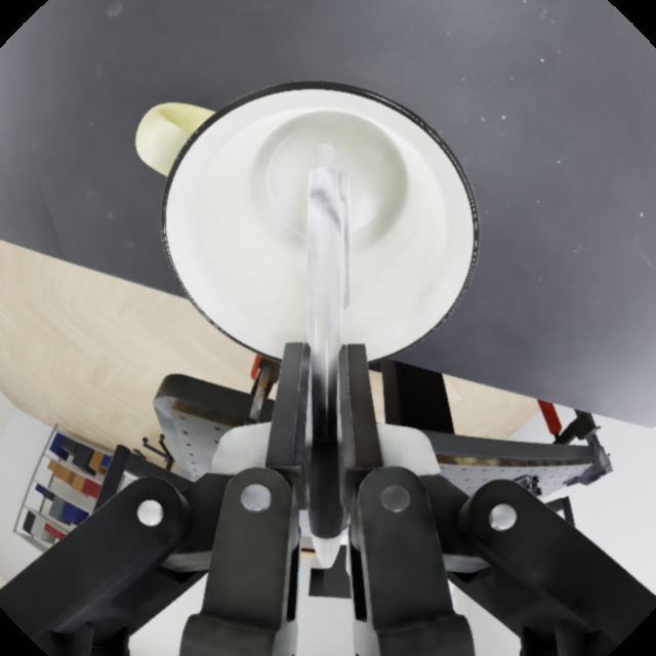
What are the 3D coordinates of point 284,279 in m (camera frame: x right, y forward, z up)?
(-0.020, 0.137, 0.023)

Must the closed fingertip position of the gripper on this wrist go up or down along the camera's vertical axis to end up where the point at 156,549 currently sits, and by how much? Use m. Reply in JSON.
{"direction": "down", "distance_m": 0.022}

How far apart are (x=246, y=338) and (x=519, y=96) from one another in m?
0.18

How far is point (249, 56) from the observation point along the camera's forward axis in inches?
3.85

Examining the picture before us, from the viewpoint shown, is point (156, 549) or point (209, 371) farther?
point (209, 371)

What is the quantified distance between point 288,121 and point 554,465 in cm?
44.3

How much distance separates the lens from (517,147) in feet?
0.38

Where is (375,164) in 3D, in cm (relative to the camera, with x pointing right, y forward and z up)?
(2.4, 13.1, 8.1)

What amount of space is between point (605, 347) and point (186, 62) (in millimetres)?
409

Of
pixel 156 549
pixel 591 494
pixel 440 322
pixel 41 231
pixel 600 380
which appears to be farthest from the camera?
pixel 591 494

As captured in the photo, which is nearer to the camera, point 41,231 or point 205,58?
point 205,58

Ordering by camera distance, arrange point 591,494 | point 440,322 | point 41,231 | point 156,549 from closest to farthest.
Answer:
point 156,549 < point 440,322 < point 41,231 < point 591,494

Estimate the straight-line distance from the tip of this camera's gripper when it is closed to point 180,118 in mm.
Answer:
111

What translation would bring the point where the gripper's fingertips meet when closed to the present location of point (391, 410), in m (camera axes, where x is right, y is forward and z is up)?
(0.098, 0.355, -0.115)

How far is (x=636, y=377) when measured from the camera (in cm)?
24.4

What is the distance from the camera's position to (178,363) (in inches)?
57.99

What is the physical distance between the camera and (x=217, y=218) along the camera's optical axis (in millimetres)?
104

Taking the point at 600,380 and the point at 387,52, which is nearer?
the point at 387,52

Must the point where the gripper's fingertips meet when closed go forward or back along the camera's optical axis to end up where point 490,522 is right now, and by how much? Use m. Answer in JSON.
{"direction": "back", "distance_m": 0.050}

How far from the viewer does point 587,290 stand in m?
0.17

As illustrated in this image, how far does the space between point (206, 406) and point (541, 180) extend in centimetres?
28.0

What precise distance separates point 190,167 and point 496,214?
16.0cm

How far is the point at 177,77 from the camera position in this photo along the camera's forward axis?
102 mm

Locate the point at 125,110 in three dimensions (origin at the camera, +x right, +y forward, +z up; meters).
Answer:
(-0.117, 0.110, 0.126)

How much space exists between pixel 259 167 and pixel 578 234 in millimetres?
205

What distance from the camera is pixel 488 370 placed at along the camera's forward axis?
240 millimetres

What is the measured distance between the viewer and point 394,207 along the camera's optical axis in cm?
14.4
